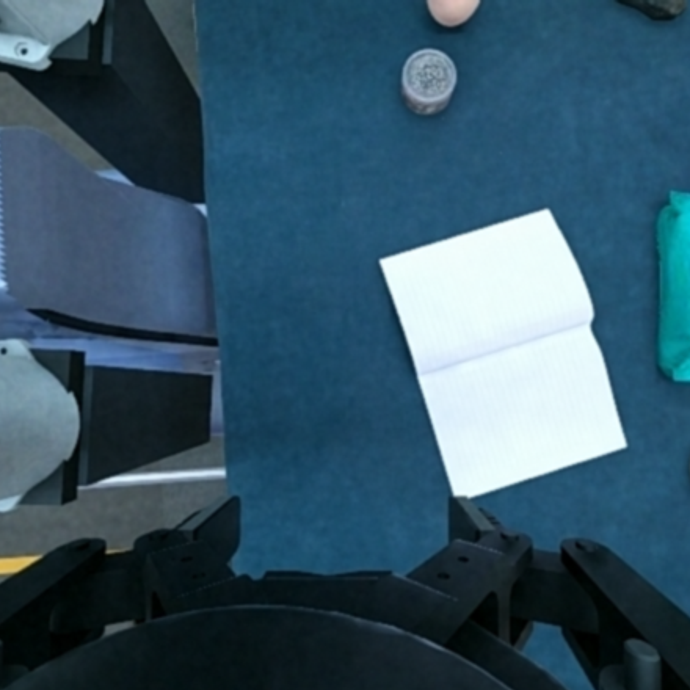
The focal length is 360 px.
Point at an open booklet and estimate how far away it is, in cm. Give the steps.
Location: (552, 408)
Edges: (469, 232), (546, 473)
Size in the image = sqrt((546 - 469)^2 + (473 - 232)^2) = 253 px
True size ≈ 29.5 cm
Depth = focal length * true size / size in the image = 360 * 29.5 / 253 = 42.0 cm
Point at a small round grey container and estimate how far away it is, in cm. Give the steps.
Location: (435, 83)
Edges: (428, 49), (428, 105)
Size in the image = 105 - 49 = 56 px
True size ≈ 6.5 cm
Depth = focal length * true size / size in the image = 360 * 6.5 / 56 = 41.8 cm
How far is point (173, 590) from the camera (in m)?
0.068
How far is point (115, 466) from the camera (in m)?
0.460
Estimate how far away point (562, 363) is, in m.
0.414
